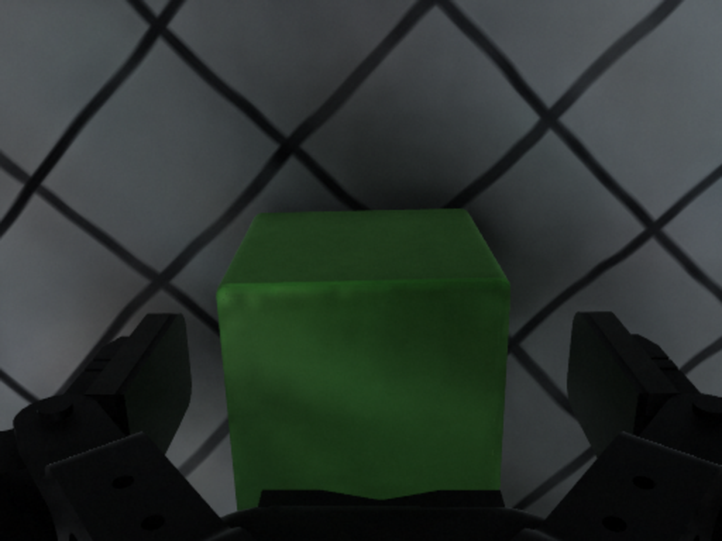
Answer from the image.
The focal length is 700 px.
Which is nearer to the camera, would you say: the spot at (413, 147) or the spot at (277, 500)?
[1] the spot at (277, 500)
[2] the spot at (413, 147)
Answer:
1
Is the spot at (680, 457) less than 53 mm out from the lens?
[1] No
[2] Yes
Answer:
1
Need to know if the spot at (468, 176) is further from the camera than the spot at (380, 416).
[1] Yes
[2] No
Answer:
1
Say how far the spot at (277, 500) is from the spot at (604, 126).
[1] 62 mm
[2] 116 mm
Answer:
2
